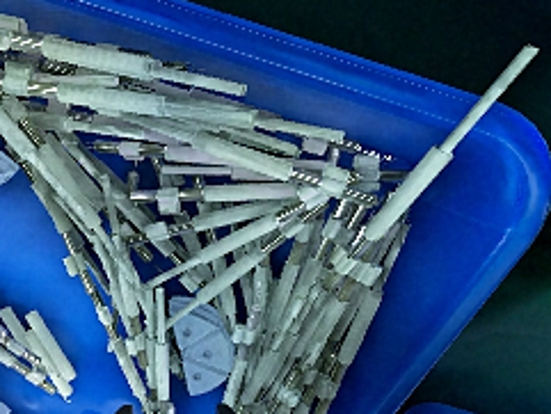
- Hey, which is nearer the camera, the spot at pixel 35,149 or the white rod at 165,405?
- the spot at pixel 35,149
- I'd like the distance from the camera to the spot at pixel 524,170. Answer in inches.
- 4.2in
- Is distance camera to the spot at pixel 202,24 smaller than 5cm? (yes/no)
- no
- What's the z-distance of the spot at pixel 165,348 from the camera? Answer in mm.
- 121mm
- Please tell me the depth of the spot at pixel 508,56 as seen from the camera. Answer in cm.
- 12.9cm
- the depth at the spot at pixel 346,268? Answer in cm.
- 11.9cm
